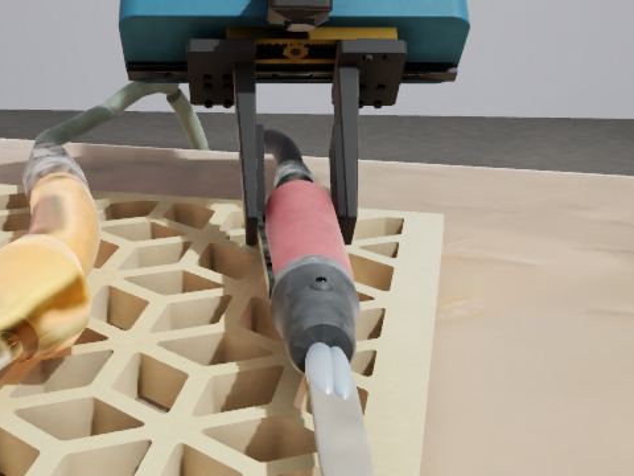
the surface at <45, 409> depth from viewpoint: 0.296 m
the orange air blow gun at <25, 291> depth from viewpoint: 0.296 m
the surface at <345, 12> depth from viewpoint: 0.403 m
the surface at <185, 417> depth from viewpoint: 0.290 m
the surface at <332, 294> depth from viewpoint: 0.296 m
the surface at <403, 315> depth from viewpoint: 0.356 m
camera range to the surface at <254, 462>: 0.270 m
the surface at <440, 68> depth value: 0.432 m
